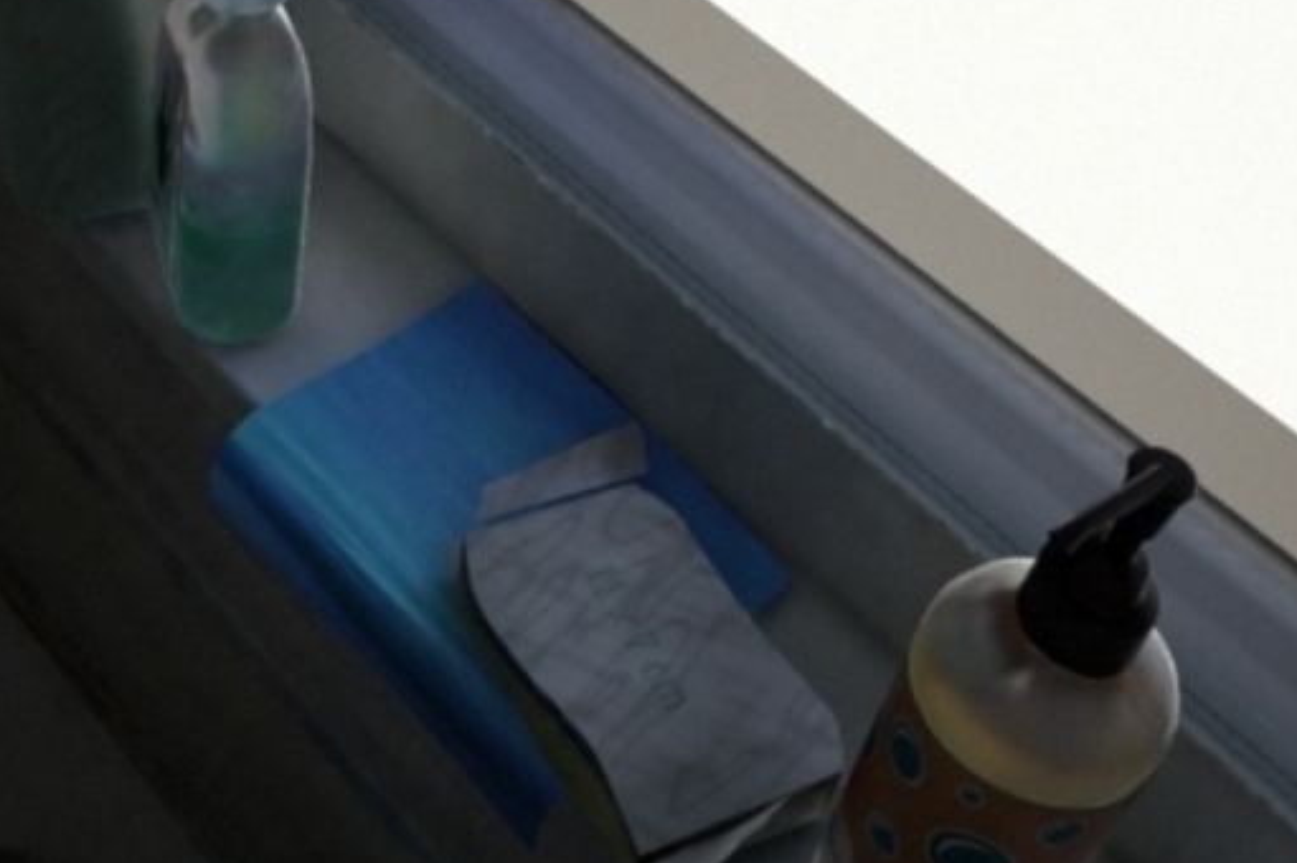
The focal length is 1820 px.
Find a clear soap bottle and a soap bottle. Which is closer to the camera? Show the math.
Clear soap bottle: at (229, 130), depth ≈ 55.0 cm
Soap bottle: at (917, 821), depth ≈ 42.1 cm
Depths: 42.1 < 55.0
Closer to the camera: soap bottle
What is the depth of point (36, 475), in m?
0.841
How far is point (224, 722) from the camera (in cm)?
77.7
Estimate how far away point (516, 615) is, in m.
0.516
